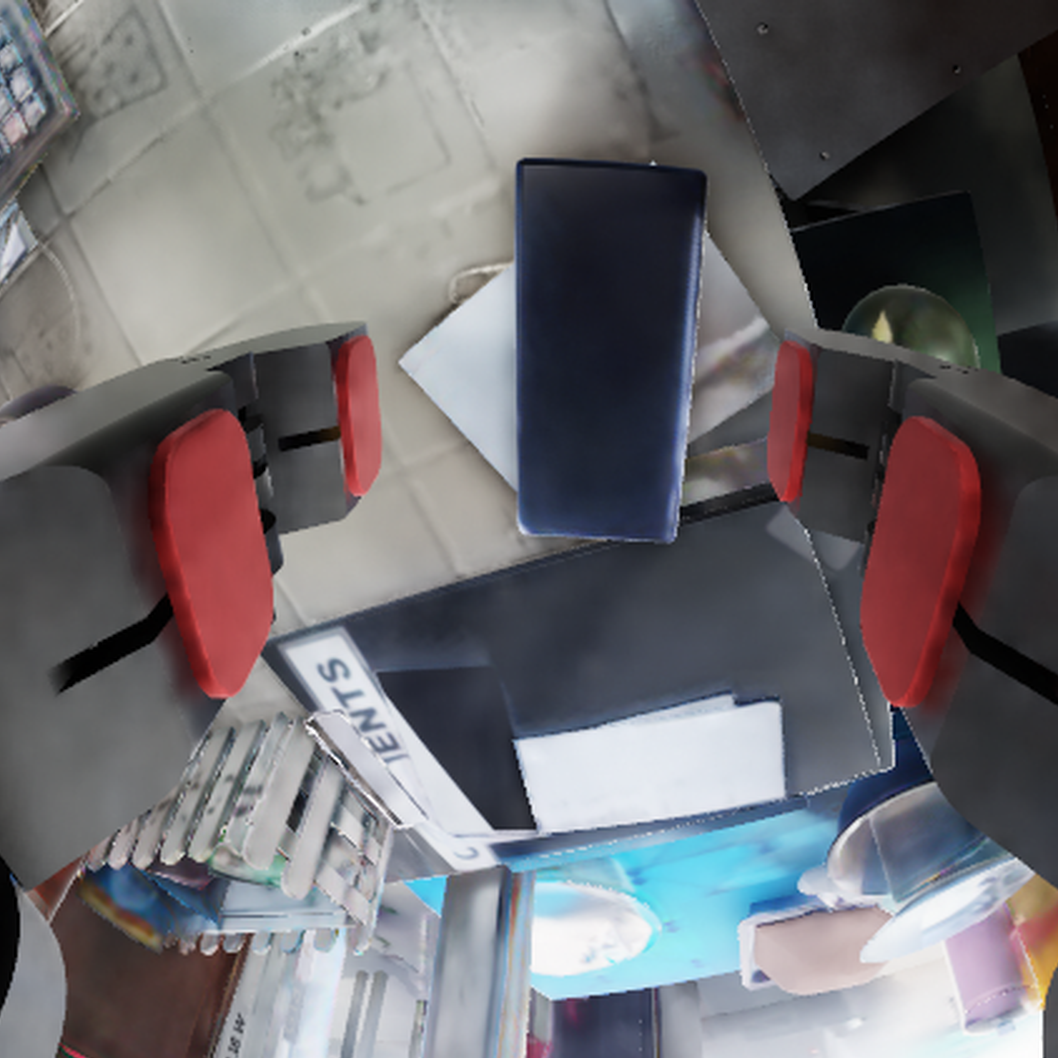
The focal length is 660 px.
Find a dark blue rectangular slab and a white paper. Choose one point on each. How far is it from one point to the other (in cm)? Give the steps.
Dark blue rectangular slab: at (572, 455), depth: about 26.7 cm
White paper: at (633, 773), depth: about 39.4 cm
Offset in the image plane: about 16.9 cm
Depth offset = 39.4 - 26.7 = 12.7 cm
Straight-line distance = sqrt(offset in the image plane^2 + depth offset^2) = sqrt(16.9^2 + 12.7^2) = 21.1 cm
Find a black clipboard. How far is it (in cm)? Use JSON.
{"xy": [512, 653], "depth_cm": 34.6}
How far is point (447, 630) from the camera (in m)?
0.338
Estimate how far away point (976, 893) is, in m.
0.559
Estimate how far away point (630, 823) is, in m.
0.430
